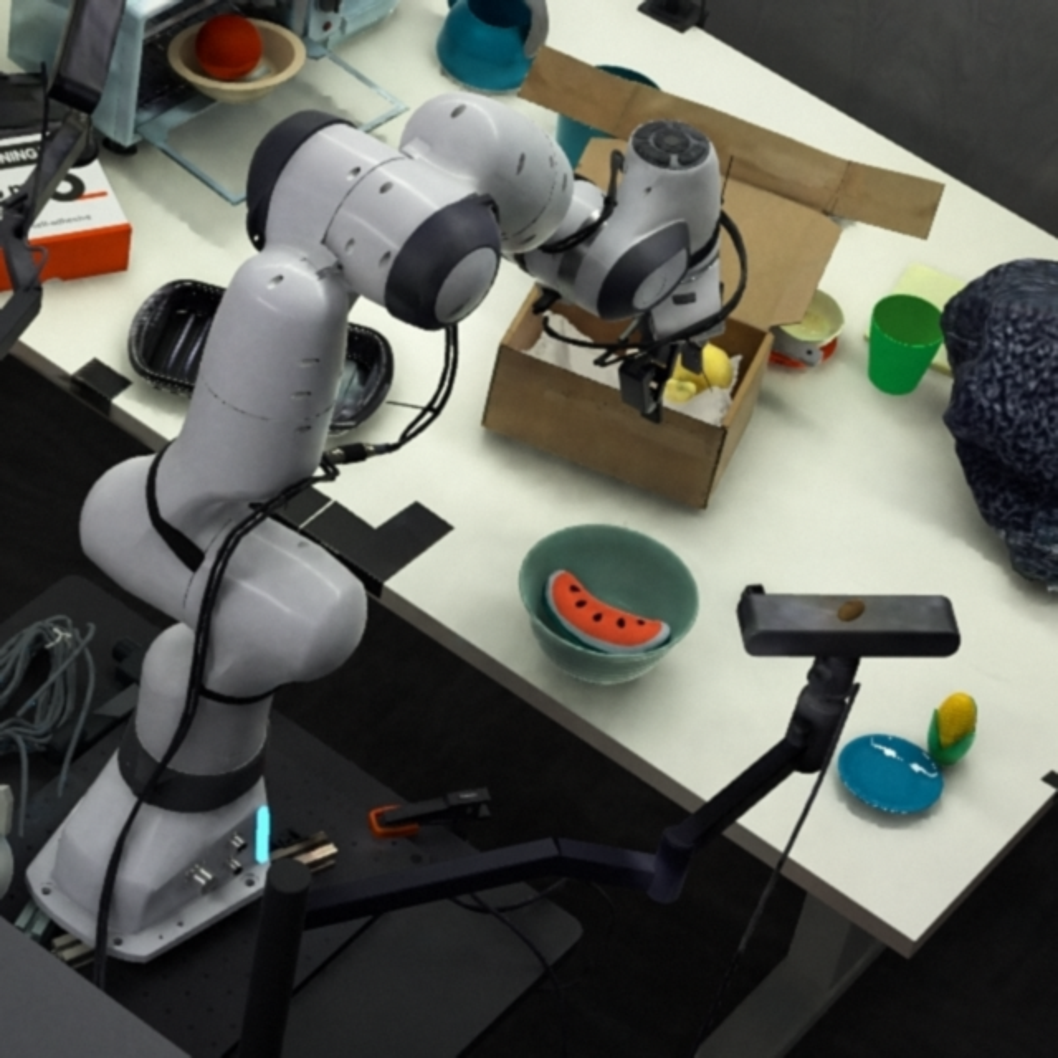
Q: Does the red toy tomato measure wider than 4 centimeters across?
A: yep
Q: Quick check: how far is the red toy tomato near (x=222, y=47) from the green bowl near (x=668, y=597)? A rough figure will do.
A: 81 centimeters
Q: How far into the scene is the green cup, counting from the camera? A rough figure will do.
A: 391 centimeters
